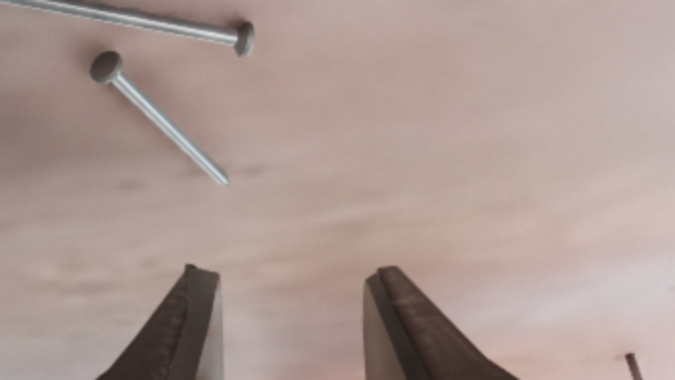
**Question:** Tell me the distance between the silver nail located at (x=113, y=71) and the spot at pixel (x=423, y=270).
**Answer:** The distance is about 9.2 cm.

**Question:** Please tell me the depth of the silver nail located at (x=113, y=71) as seen from the camera.
**Answer:** Its depth is about 13.2 cm.

**Question:** Depth estimate for the spot at pixel (x=16, y=14), please.
**Answer:** That's 12.5 cm.

**Question:** More than 12 cm between the camera and the spot at pixel (x=603, y=111)? Write 1 for yes and 0 for no.
**Answer:** 1

**Question:** distance from camera to the spot at pixel (x=331, y=342)?
**Answer:** Around 23.0 cm.

**Question:** distance from camera to the spot at pixel (x=31, y=137)?
**Answer:** The depth is 14.7 cm.

